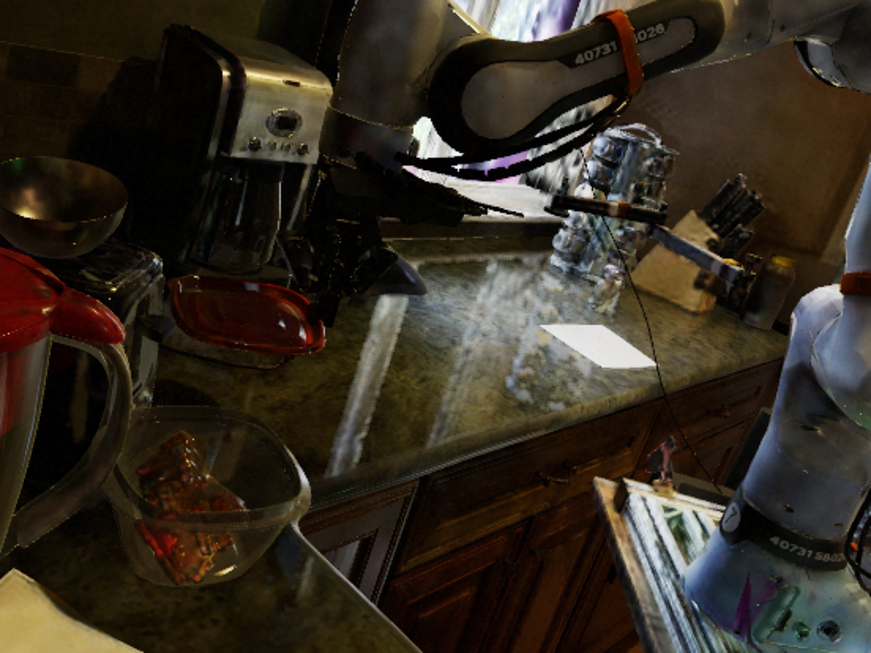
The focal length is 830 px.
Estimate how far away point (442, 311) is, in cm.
145.1
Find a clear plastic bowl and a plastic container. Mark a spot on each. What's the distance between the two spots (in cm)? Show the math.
Clear plastic bowl: at (272, 475), depth ≈ 72.9 cm
Plastic container: at (254, 320), depth ≈ 83.7 cm
Offset across the image ≈ 13.3 cm
Depth offset = 83.7 − 72.9 = 10.8 cm
Straight-line distance = √(offset across the image² + depth offset²) = √(13.3² + 10.8²) = 17.1 cm
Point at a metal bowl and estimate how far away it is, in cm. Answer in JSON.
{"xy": [11, 201], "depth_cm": 75.3}
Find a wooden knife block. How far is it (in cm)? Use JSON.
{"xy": [701, 224], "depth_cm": 188.5}
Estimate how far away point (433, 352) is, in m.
1.263
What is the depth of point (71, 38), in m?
1.148
